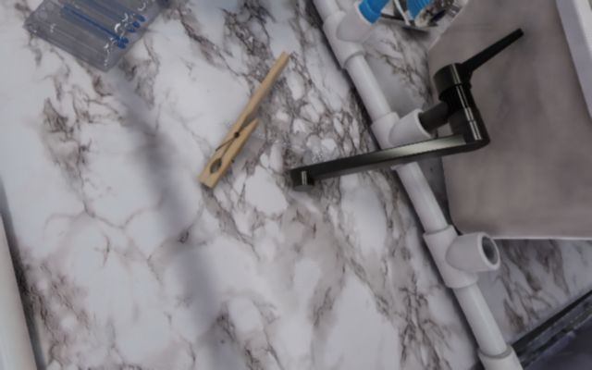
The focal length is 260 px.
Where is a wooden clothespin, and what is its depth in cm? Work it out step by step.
Location: (238, 142)
Endpoints: (206, 184), (289, 56)
Apparent span = √((289 − 206)² + (184 − 56)²) = 153 px
Physical span ≈ 17.6 cm
Depth = focal length × physical span / apparent span = 260 × 17.6 / 153 = 29.9 cm
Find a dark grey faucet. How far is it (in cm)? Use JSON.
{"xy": [459, 114], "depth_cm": 25.1}
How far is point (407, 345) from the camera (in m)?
0.287
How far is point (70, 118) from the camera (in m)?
0.276
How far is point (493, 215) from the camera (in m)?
0.269
